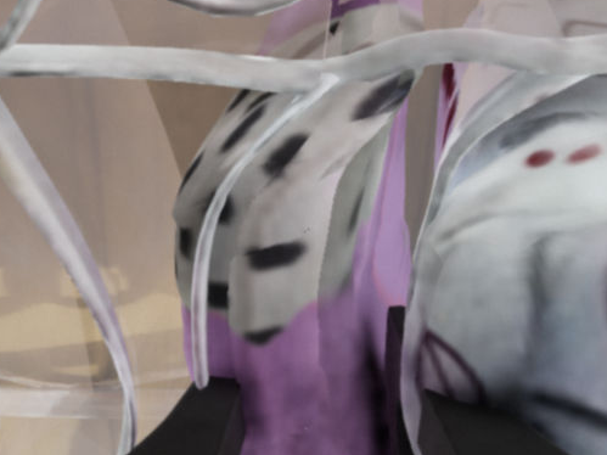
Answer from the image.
The distance between the lens and the spot at pixel x=417, y=271 is 8.2 centimetres.
The distance between the lens and the spot at pixel x=247, y=364 is 8.8 centimetres.
The distance between the lens and the spot at pixel x=313, y=153 is 7.4 centimetres.
The distance between the lens and the spot at pixel x=209, y=74 is 7.6 centimetres.
